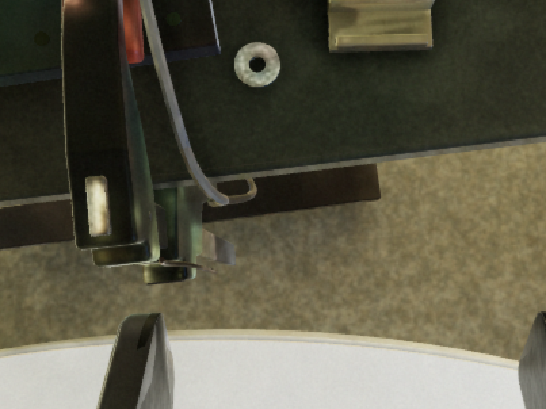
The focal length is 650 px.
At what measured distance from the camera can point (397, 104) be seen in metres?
0.266

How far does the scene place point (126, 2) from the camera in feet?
0.828

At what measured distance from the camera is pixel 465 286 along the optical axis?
0.997m

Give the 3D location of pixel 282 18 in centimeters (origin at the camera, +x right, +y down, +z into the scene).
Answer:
(0.4, -7.8, 27.2)

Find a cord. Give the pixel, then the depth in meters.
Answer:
(153, 42), 0.234 meters

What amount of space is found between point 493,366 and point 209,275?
760 mm

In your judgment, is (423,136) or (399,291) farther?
(399,291)

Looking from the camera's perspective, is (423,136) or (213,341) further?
(213,341)

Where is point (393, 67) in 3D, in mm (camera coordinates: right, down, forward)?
(51, -58, 267)

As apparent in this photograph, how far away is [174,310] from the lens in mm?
1023

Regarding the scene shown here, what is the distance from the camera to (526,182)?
3.312ft

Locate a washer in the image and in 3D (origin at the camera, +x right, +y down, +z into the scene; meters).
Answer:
(273, 75), at (0.000, -0.053, 0.267)

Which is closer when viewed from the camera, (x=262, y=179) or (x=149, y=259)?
(x=149, y=259)

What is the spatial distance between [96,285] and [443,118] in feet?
2.822

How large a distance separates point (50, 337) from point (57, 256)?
0.125 m

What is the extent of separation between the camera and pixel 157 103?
0.271m

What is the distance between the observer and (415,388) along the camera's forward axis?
0.968 ft

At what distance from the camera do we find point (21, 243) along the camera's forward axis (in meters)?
0.988

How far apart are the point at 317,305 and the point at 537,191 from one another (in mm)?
396
